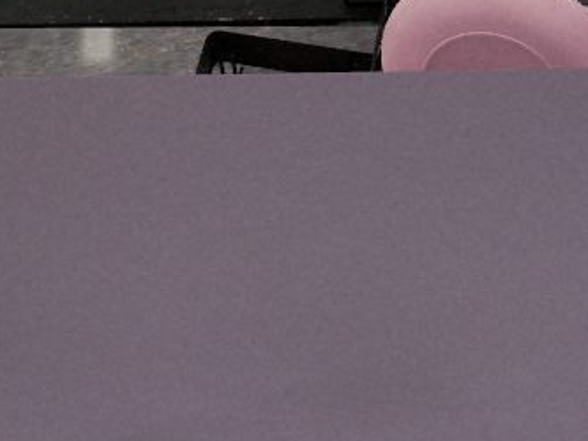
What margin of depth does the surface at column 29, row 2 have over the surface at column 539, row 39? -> The surface at column 29, row 2 is 0.52m farther back.
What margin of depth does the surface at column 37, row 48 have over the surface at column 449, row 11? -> The surface at column 37, row 48 is 0.48m farther back.
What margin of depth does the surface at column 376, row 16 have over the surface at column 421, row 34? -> The surface at column 376, row 16 is 0.46m farther back.
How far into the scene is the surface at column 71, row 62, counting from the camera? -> 1.67m.
